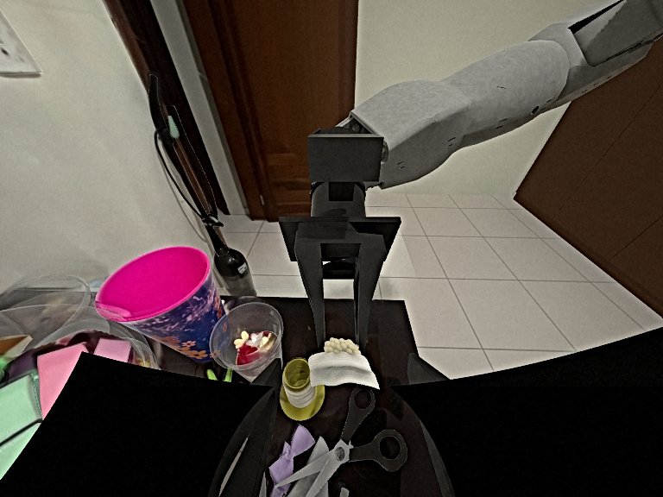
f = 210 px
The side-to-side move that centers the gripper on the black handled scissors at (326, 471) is 0.5 in left.
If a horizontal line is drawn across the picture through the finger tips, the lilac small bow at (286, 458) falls below it.
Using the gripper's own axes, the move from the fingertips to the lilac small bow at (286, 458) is 2.1 in left, 7.0 in down and 2.2 in forward.
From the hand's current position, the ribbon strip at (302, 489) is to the left.
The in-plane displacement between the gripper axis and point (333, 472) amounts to 0.2 in left and 7.0 in down.
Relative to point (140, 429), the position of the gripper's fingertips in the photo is higher.
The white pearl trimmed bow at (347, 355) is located 0.2 in from the end effector's fingertips.
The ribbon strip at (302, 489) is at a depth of 8.2 in.
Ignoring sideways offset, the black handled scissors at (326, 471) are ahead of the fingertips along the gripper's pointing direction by 1.8 in.
